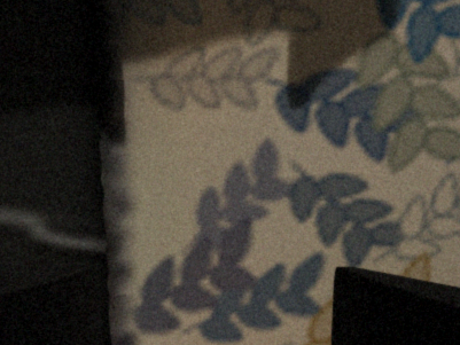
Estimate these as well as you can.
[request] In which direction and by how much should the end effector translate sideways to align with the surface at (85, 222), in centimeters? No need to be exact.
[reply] My estimate is 3 cm to the left.
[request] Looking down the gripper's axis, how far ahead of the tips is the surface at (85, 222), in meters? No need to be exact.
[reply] Close to 0.04 m.
